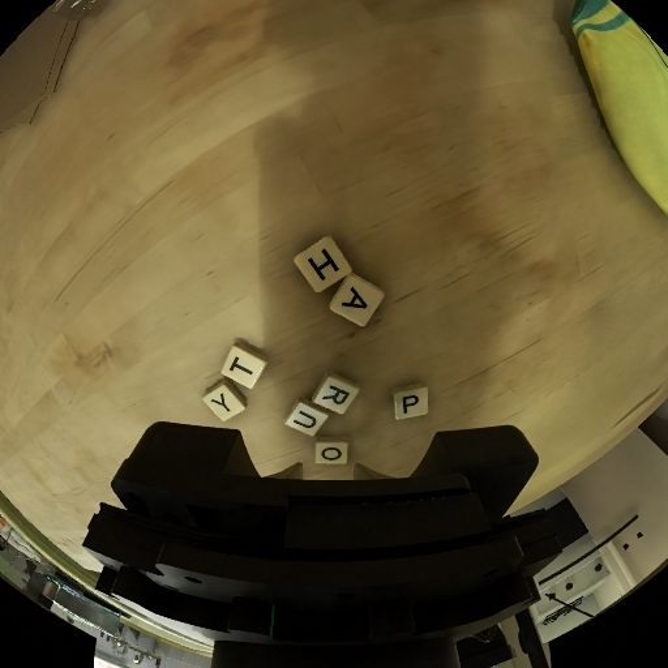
Operator question: is the letter tile seen at (355,299) to the gripper's left in this view? True or false?
False.
Align with the spot at (121,339): left or right?
Left.
Going by the picture from the wrist, should the gripper shift up or shift down to point at the letter tile seen at (355,299)?
Up.
In the wrist camera image, what side-to-side and up-down translation aligns the tool tip with the spot at (405,362)?
40 mm right / 55 mm up.
Is the spot at (516,256) less than 70 mm away from the gripper tips or not? True or false?
False.
Along the line the hand is pointing, how far ahead of the fingertips does the letter tile seen at (355,299) lie?
19 mm.
How far does the TCP still need to travel forward to reach the level of the spot at (121,339)?
23 mm.
